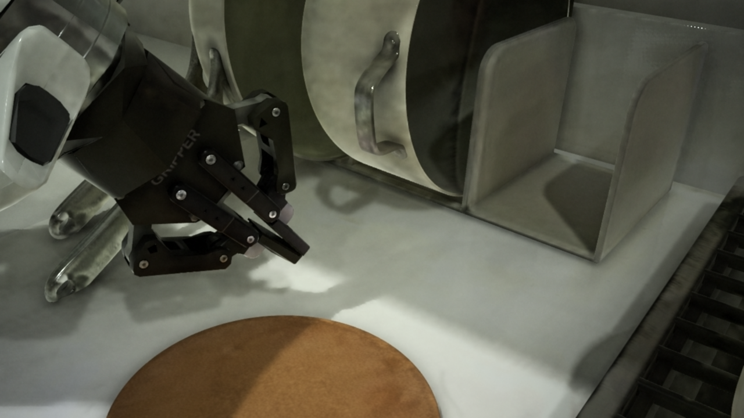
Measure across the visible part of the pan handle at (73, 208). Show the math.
Actual size ~ 2.7 cm
Edges: (64, 199), (87, 222)
Size in pixels = sqrt((87 - 64)**2 + (222 - 199)**2) = 33 px
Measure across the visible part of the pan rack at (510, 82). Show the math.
Actual size ~ 19.7 cm
Edges: (480, 220), (554, 20)
Size in pixels = sqrt((554 - 480)**2 + (220 - 20)**2) = 213 px
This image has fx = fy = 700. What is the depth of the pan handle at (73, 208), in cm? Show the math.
Depth = focal length * actual size / size in pixels = 700 * 2.7 / 33 = 57.3 cm
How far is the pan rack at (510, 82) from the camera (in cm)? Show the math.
Depth = focal length * actual size / size in pixels = 700 * 19.7 / 213 = 64.7 cm
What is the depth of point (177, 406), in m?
0.40
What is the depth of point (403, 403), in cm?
40.4
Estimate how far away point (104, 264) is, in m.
0.52
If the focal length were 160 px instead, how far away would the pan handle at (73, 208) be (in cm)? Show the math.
Depth = focal length * actual size / size in pixels = 160 * 2.7 / 33 = 13.1 cm
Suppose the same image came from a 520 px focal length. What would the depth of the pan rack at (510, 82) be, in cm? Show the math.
Depth = focal length * actual size / size in pixels = 520 * 19.7 / 213 = 48.1 cm
